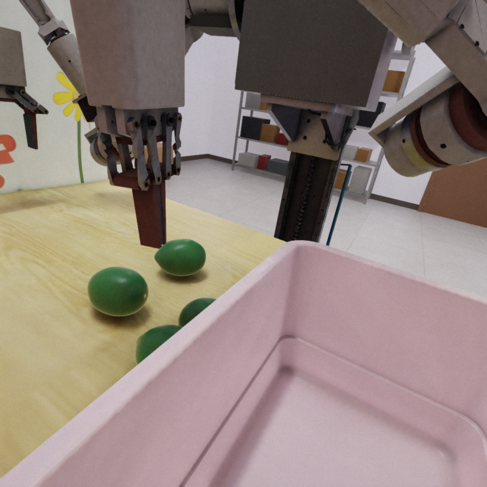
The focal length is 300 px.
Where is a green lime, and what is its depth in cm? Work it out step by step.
Position in the image: (130, 295)
Edges: (87, 291), (148, 291)
Size in the image = 148 - 87 = 61 px
Actual size ≈ 6.6 cm
Distance from the camera = focal length * actual size / size in the image = 300 * 6.6 / 61 = 32.5 cm
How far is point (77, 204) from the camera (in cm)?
66.1
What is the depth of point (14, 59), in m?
0.493
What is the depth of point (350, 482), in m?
0.229
